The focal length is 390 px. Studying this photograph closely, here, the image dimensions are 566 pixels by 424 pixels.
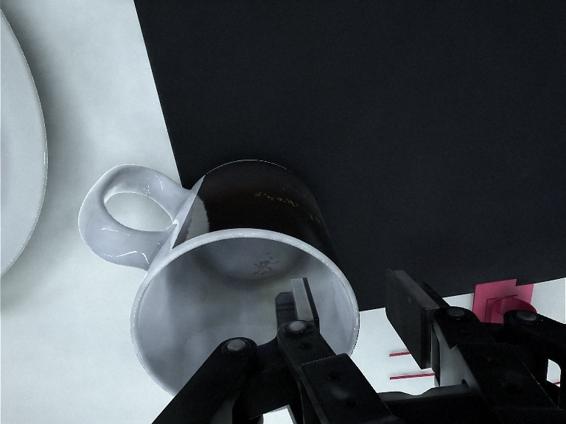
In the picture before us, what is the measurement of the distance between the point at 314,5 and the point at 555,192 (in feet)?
0.633

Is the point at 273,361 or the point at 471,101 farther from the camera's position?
the point at 471,101

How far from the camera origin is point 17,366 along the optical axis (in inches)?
10.81

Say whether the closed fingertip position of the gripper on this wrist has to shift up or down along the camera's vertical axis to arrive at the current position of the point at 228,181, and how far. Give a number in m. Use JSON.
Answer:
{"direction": "up", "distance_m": 0.049}

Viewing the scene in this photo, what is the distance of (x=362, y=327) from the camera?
286 mm

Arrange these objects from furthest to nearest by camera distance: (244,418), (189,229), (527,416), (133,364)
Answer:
1. (133,364)
2. (189,229)
3. (244,418)
4. (527,416)

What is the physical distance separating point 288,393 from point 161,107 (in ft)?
0.536

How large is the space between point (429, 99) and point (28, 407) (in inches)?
13.83

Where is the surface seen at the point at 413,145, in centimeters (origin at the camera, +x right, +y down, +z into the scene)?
(7.8, -4.0, 23.2)

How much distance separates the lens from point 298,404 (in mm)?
113

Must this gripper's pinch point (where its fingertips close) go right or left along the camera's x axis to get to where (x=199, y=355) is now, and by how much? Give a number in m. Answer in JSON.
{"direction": "left", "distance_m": 0.066}

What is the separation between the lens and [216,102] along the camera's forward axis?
0.214 meters

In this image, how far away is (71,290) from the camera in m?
0.254

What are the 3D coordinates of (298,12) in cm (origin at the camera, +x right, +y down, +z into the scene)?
(0.8, -10.2, 20.0)

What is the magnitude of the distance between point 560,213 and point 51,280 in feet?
1.103

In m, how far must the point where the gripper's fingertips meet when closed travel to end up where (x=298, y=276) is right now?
0.077

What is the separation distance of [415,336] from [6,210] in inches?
8.25

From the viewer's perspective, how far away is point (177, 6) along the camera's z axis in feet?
0.638

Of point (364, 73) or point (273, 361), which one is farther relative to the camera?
point (364, 73)

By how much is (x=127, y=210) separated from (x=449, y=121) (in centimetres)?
20.0

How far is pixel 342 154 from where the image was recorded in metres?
0.231

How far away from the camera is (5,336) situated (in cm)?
26.4

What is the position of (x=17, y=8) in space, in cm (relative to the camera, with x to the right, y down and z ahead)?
(-13.0, -10.0, 19.1)

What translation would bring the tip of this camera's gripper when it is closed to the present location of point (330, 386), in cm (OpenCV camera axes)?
(-1.7, 0.2, -8.1)

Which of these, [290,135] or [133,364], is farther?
[133,364]

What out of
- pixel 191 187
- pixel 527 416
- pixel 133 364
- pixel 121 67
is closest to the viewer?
pixel 527 416

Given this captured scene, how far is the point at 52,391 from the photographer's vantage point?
0.286 metres
